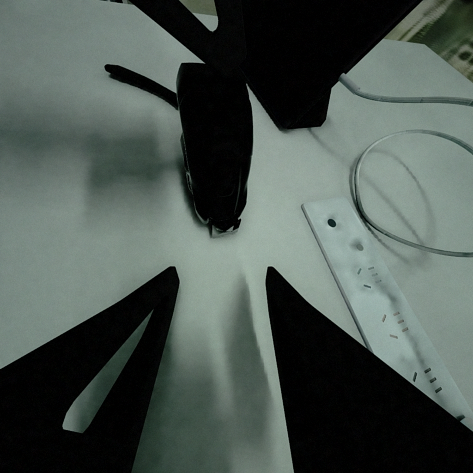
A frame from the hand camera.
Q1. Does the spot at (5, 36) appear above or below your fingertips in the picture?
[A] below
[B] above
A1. [B]

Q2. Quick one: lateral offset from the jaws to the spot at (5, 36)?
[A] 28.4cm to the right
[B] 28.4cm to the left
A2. [B]

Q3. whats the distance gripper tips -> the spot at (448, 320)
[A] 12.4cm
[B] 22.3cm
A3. [B]

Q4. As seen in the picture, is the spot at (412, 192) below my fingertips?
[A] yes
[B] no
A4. [B]

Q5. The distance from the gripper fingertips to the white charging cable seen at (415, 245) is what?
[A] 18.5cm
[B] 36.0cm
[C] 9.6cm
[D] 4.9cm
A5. [A]

